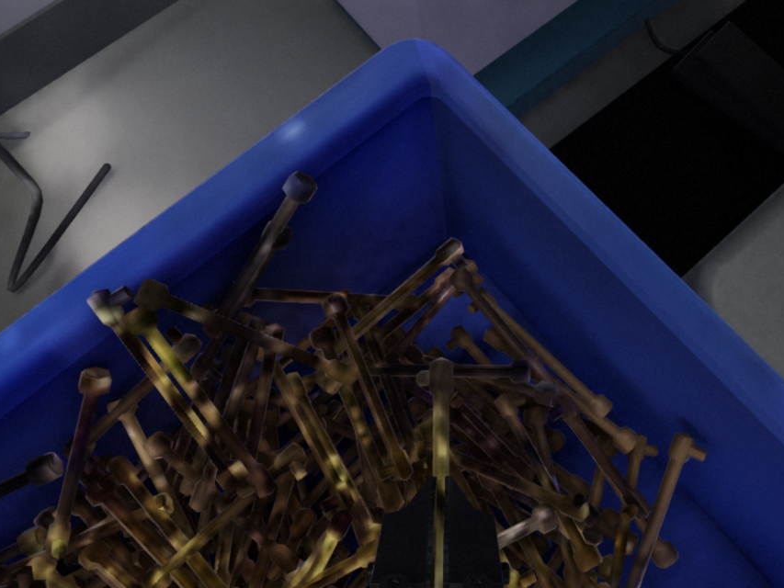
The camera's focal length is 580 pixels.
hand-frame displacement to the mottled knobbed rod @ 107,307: left: 0.11 m; up: 0.05 m; forward: 0.02 m
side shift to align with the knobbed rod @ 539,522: right: 0.04 m
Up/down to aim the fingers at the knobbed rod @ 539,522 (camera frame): down
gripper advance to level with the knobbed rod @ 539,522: 0.04 m
